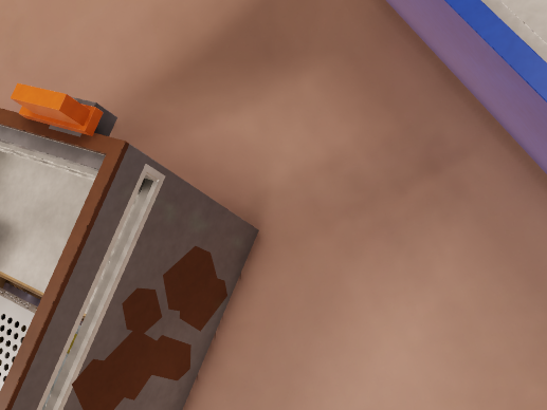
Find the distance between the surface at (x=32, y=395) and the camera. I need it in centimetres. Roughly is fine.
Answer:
31 cm
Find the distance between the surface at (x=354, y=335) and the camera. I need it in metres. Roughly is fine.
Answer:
0.37 m
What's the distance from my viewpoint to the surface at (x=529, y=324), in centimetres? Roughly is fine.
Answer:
34 cm
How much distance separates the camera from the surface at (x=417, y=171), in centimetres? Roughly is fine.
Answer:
39 cm
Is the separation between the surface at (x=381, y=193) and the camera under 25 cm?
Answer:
no
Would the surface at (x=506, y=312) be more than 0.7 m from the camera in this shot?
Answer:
no
